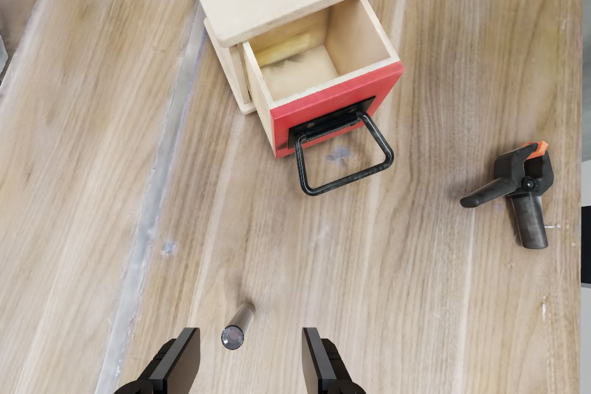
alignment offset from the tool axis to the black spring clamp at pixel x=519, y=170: right by 265 mm, up by 104 mm
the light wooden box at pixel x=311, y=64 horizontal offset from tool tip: right by 62 mm
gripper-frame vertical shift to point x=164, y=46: up by 286 mm
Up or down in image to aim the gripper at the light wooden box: up
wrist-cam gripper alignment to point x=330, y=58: right by 85 mm, up by 248 mm
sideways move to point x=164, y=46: left by 134 mm
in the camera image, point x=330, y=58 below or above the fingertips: above
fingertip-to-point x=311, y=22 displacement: right by 55 mm, up by 267 mm, forward by 145 mm
